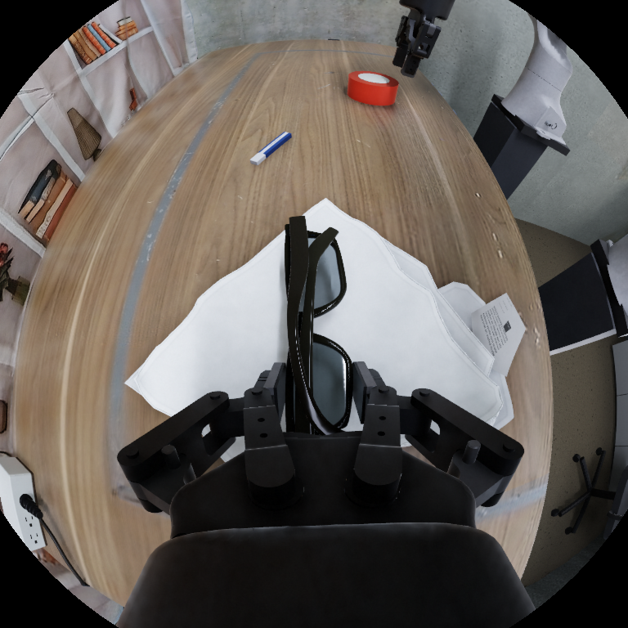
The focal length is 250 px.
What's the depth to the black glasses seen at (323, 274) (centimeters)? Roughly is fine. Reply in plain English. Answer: Close to 17 centimetres.
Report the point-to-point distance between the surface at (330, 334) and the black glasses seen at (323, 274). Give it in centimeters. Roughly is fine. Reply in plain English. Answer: My estimate is 5 centimetres.
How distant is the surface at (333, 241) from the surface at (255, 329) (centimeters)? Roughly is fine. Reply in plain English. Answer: roughly 9 centimetres
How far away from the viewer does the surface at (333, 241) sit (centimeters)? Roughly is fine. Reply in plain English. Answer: About 17 centimetres.
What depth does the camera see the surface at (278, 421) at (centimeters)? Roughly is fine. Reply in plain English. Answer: 8 centimetres from the camera.
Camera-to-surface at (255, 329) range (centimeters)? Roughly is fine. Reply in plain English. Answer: Maybe 19 centimetres.
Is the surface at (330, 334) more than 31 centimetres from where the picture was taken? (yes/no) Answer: No
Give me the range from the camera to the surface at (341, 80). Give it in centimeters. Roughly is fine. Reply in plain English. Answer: Roughly 37 centimetres.
